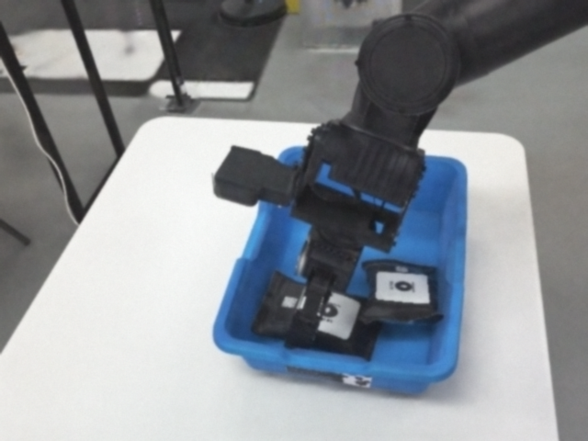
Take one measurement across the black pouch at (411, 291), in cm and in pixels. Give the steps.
Actual size ≈ 7.4 cm
Opposite edges: (369, 291), (438, 292)
Size in pixels = sqrt((438 - 369)^2 + (292 - 291)^2) = 69 px
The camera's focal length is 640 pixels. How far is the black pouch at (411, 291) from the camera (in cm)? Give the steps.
Distance from the camera = focal length * actual size / size in pixels = 640 * 7.4 / 69 = 68.6 cm
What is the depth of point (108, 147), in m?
2.29
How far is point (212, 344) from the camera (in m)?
0.71
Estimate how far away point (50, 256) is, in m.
1.92
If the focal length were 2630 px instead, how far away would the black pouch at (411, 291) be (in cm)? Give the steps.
Distance from the camera = focal length * actual size / size in pixels = 2630 * 7.4 / 69 = 282.1 cm
